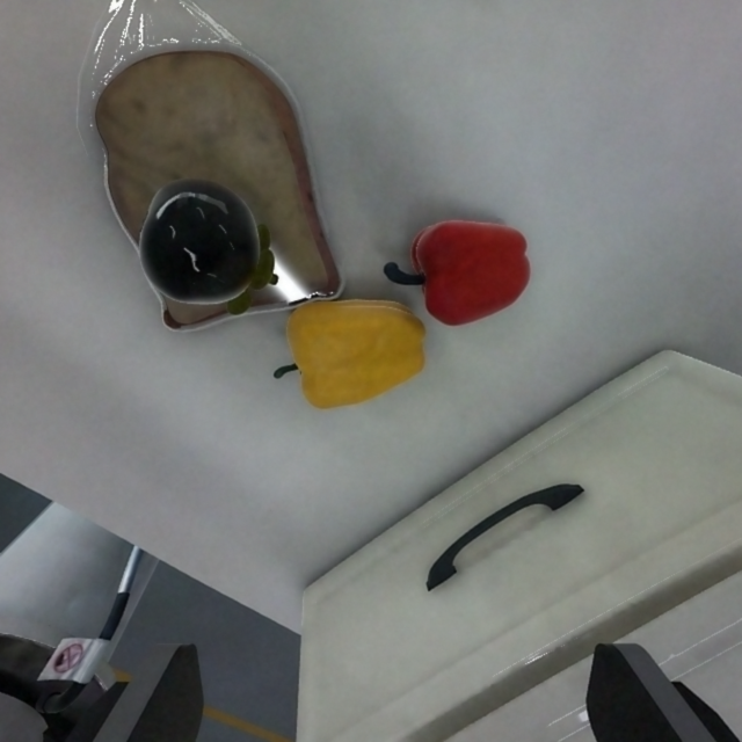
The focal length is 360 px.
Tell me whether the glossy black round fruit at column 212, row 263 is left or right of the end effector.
left
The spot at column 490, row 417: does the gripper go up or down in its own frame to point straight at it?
down
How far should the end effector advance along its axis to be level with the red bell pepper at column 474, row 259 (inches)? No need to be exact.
approx. 6 inches
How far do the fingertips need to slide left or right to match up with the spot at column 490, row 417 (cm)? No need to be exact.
10 centimetres right
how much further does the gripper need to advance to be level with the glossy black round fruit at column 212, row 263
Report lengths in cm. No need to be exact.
approx. 12 centimetres
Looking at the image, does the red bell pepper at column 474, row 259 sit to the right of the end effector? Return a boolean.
true
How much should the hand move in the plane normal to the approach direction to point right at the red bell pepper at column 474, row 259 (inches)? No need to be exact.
2 inches right, 4 inches up
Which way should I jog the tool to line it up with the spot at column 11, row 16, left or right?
left
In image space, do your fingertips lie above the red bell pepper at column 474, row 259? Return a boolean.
false
